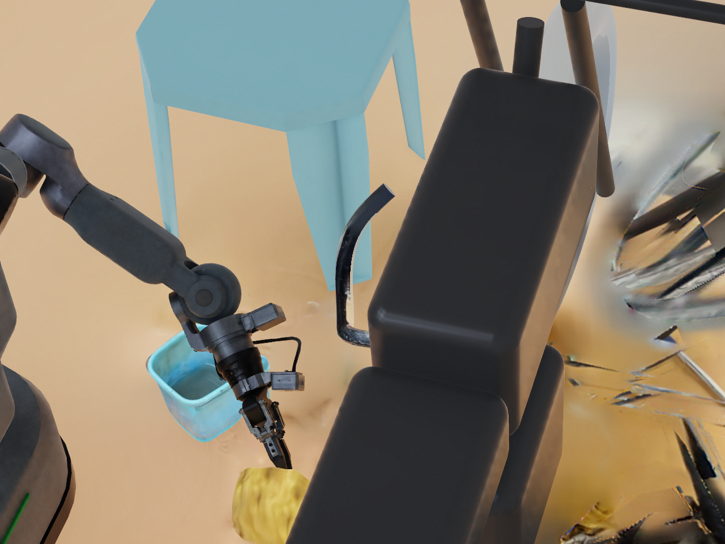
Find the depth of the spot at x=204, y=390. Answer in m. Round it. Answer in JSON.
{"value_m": 3.3}
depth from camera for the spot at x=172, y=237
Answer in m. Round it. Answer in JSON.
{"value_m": 3.0}
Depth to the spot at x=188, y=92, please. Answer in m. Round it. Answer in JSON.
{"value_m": 3.2}
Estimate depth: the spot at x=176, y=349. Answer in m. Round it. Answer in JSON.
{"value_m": 3.2}
